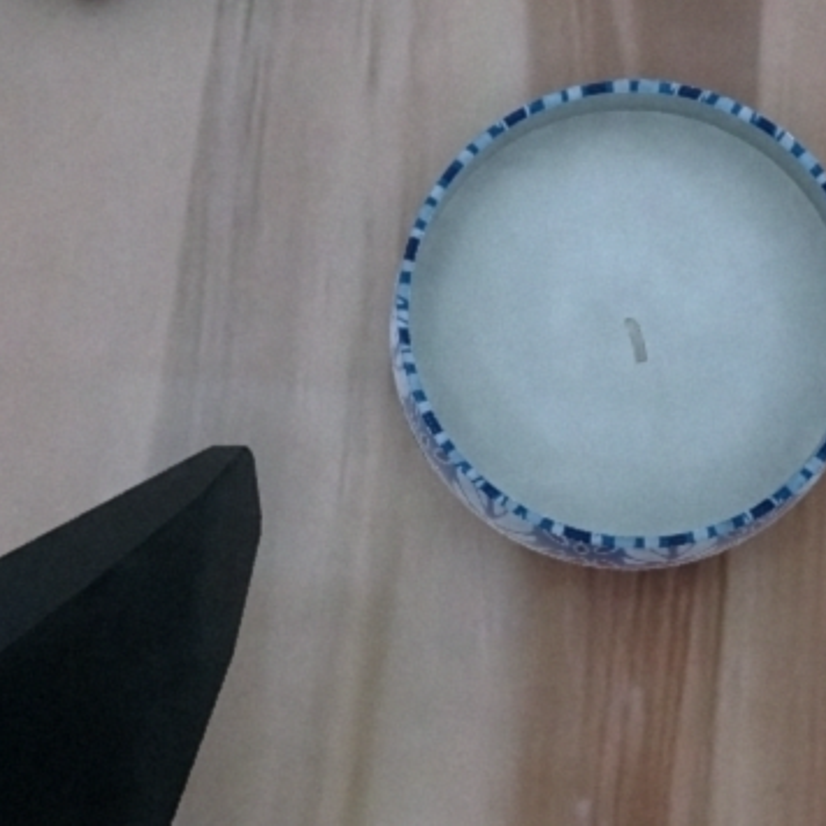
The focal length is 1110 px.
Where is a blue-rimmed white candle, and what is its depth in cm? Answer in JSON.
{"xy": [657, 314], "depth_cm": 14.1}
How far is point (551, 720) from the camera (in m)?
0.16
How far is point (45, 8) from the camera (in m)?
0.18
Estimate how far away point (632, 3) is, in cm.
17.7
